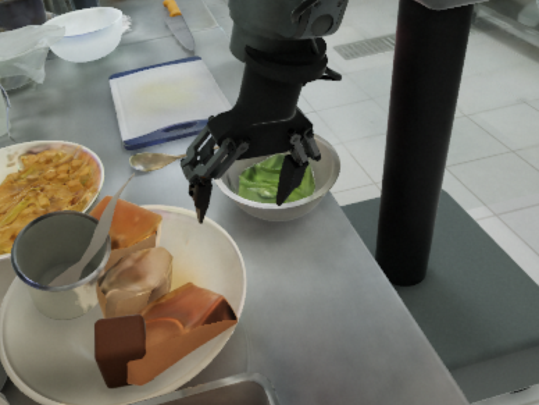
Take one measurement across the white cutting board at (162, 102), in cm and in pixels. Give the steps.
Physical span ≈ 19.7 cm
Endpoints: (117, 113), (220, 90)
Span in the image = sqrt((220 - 117)^2 + (113 - 90)^2) = 106 px
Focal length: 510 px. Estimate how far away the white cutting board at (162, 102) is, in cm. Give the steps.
Depth = focal length * physical span / span in the image = 510 * 19.7 / 106 = 94.8 cm
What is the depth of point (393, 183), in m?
1.13
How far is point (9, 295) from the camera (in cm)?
54.8
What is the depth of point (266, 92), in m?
0.39
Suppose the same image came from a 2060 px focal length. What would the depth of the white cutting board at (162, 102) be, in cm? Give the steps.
Depth = focal length * physical span / span in the image = 2060 * 19.7 / 106 = 382.8 cm
